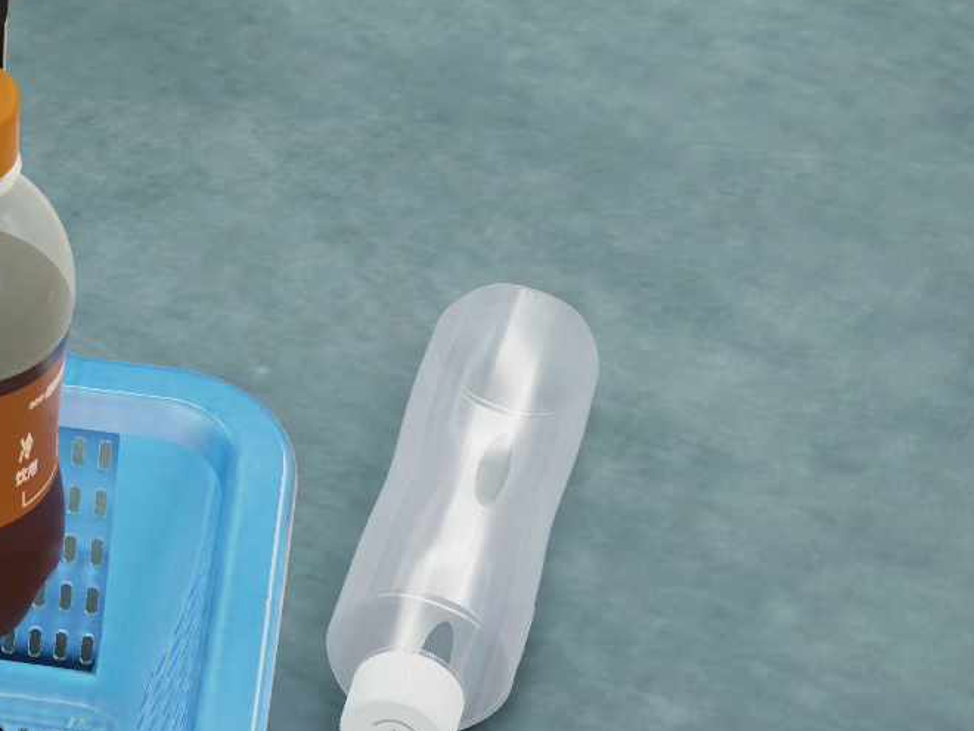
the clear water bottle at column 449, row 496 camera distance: 98.4 cm
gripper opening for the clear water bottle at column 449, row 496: 5.0 cm
